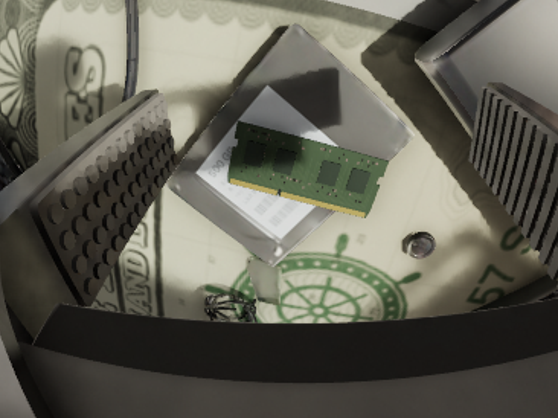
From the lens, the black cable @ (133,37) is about 0.14 m away.
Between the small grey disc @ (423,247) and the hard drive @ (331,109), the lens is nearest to the hard drive.
